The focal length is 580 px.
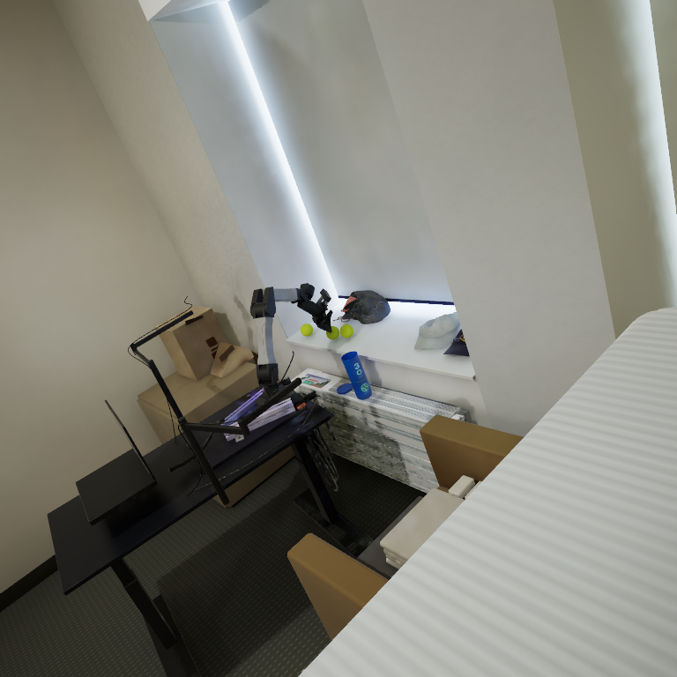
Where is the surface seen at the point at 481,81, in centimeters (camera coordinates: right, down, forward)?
(36.2, -64.9, 146.4)

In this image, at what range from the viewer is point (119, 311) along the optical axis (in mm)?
3378

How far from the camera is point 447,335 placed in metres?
2.379

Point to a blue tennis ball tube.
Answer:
(350,359)

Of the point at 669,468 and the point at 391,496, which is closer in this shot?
the point at 669,468

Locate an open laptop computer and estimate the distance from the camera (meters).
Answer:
(112, 496), 2.058 meters

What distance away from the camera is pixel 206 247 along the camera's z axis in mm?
3183

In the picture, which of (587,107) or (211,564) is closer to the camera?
(587,107)

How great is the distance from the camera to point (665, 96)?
1560mm

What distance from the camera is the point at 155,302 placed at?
3504 millimetres

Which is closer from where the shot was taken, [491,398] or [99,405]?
[491,398]

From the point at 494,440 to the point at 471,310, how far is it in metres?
0.427

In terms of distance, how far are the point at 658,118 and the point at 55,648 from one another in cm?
324.3

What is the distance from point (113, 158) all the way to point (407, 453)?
2312 millimetres

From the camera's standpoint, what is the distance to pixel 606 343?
1596 millimetres

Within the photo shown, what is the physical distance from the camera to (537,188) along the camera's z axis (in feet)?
4.940

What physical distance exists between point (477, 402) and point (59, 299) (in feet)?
7.634

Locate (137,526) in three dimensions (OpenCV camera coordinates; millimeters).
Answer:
(-707, 661, 2038)

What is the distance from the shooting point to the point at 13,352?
10.048ft

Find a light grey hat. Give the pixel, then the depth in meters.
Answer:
(433, 336), 2.403 meters
